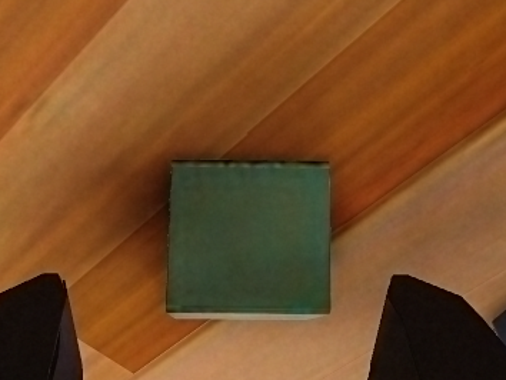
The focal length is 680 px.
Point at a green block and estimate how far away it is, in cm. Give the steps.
Pixel: (253, 252)
Edges: (168, 238), (329, 240)
Span in the image = √((329 - 168)² + (240 - 238)²) = 161 px
Actual span ≈ 2.9 cm
Depth = focal length × actual span / span in the image = 680 × 2.9 / 161 = 12.2 cm
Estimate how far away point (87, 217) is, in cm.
13.3
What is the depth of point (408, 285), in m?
0.108
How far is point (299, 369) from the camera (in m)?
0.160
